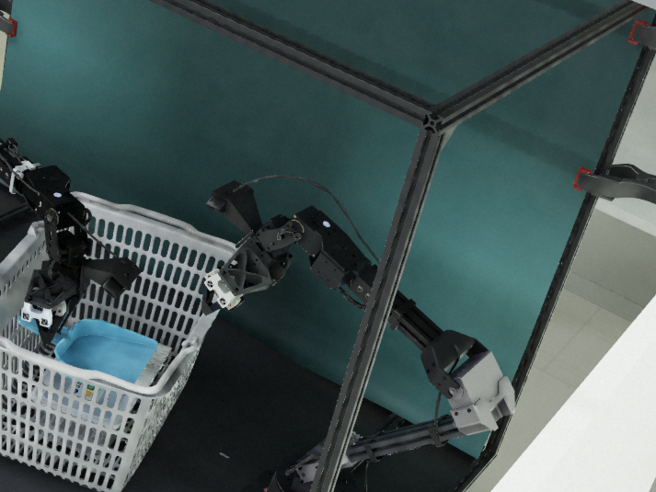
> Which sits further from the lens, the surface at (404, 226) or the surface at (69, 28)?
surface at (69, 28)
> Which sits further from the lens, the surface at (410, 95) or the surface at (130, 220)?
surface at (130, 220)
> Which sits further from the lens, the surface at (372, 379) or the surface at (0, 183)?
surface at (0, 183)
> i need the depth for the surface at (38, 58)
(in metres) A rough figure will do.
2.4
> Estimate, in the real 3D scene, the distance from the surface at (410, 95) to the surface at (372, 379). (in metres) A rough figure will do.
1.1
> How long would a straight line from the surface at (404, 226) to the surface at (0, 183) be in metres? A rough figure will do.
1.6
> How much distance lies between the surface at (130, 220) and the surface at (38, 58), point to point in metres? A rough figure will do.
0.5
